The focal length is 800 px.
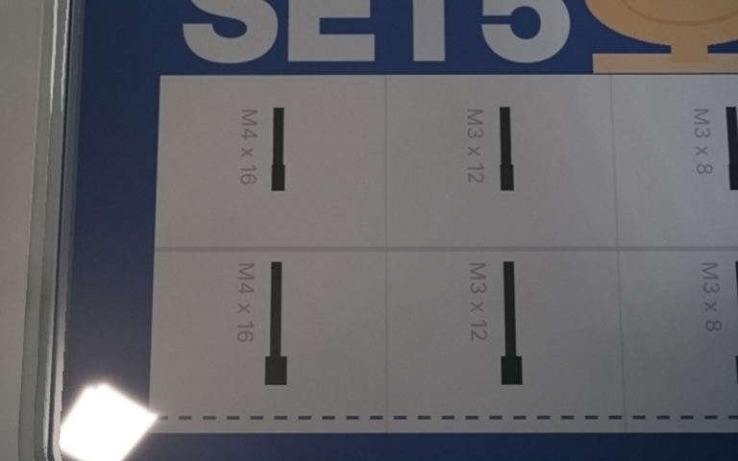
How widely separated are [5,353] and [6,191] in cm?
1.9

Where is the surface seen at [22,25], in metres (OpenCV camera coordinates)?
(-0.043, -0.025, 0.099)

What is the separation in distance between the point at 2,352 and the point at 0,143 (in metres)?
0.025

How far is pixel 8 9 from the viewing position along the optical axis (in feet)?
0.325

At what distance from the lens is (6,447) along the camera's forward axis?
93 millimetres

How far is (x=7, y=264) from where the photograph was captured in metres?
0.095

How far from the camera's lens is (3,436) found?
0.304 feet

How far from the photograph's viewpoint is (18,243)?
96 millimetres

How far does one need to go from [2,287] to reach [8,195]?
0.037 ft

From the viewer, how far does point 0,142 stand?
0.097 m

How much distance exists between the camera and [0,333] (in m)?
0.094

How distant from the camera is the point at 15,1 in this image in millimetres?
99

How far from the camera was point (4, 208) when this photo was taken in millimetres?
96

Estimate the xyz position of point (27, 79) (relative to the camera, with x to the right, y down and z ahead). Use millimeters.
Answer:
(-42, -19, 98)

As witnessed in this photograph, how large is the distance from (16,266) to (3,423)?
0.018 meters

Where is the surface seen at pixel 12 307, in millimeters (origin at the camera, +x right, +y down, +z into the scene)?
(-42, 9, 95)
